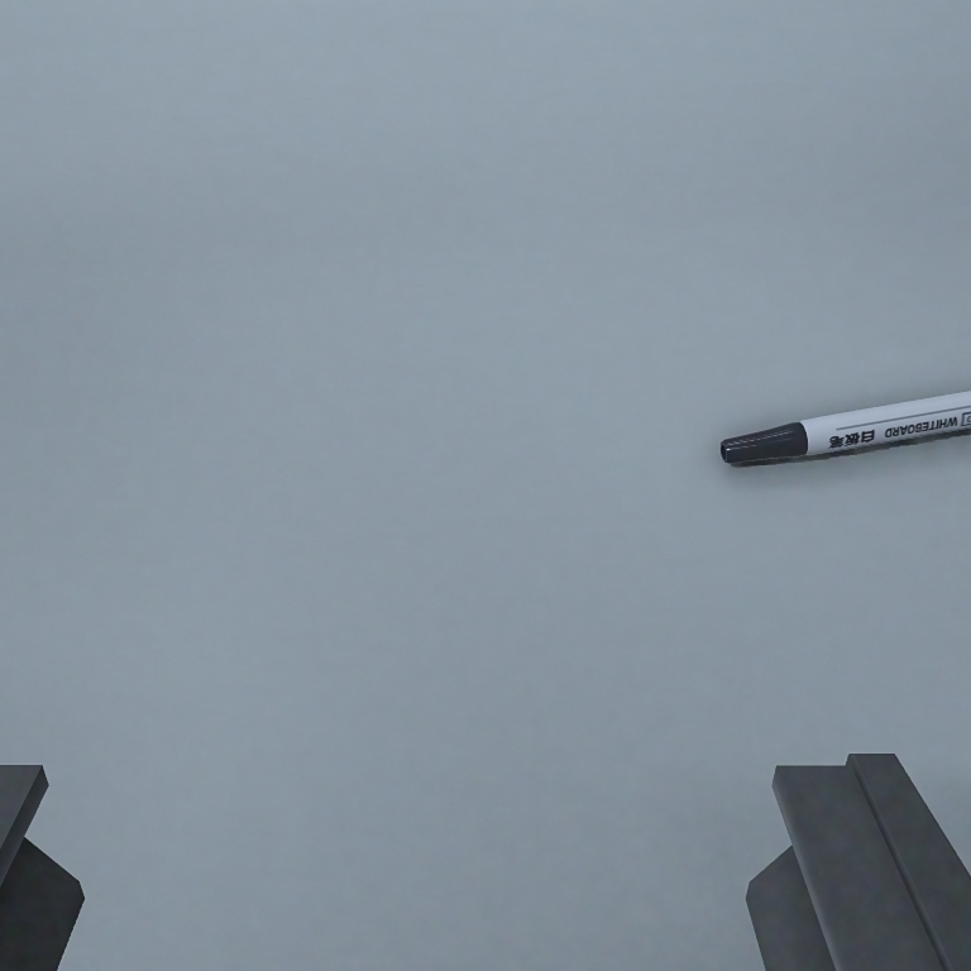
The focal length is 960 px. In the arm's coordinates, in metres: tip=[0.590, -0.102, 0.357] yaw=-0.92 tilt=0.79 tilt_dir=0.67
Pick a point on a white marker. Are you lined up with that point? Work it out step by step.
White marker: at (779, 438)
Spot straight below the gripper: (464, 740)
Gap right in the picture ≈ 0.127 m
Gap up in the picture ≈ 0.117 m
Picture right, in the arm's axes = (cos(yaw), sin(yaw)) = (cos(-0.92), sin(-0.92)) = (0.606, -0.796)
Picture up, in the arm's axes = (-sin(yaw), cos(yaw)) = (0.796, 0.606)
Move = gap right × picture right + gap up × picture up = 0.127 × (0.606, -0.796) + 0.117 × (0.796, 0.606) = (0.170, -0.030) m
New position = tip + move = (0.590, -0.102) + (0.170, -0.030) = (0.760, -0.132) m
Length of the move = √(0.170² + (-0.030)²) = 0.173 m
Lined up (within 0.02 m)? 0.173 ≥ 0.02, so no
